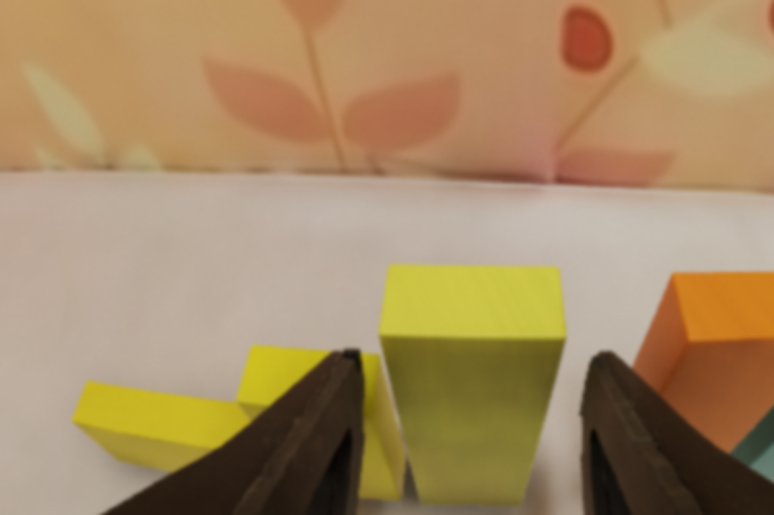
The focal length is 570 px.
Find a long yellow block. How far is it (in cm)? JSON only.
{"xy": [437, 326], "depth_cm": 8.4}
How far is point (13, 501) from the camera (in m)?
0.131
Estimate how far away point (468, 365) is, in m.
0.089
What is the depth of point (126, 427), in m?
0.128
